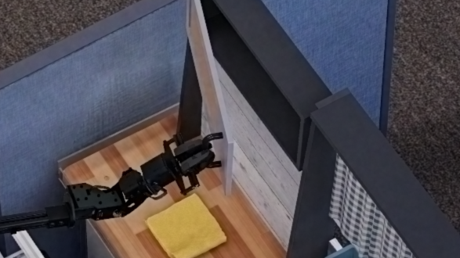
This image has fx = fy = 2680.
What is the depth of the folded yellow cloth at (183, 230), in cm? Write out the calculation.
Actual span ≈ 10.3 cm
Edge pixels: (159, 244), (212, 215)
Span in pixels = √((212 - 159)² + (244 - 215)²) = 60 px
Depth = focal length · actual span / span in pixels = 2680 · 10.3 / 60 = 460.1 cm
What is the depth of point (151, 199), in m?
4.46
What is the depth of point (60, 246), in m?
4.72
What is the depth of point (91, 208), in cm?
404.0
